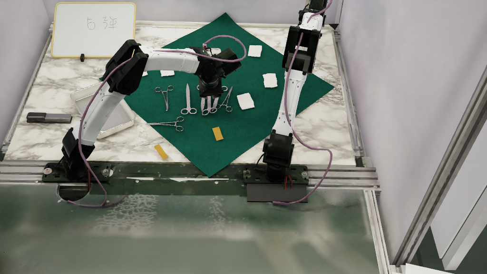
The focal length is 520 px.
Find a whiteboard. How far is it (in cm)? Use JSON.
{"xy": [79, 20], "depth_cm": 200.8}
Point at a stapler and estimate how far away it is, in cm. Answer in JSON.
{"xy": [49, 116], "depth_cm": 173.6}
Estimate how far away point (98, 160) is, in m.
1.65
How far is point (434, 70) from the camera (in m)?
1.19
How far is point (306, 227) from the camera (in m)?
1.50
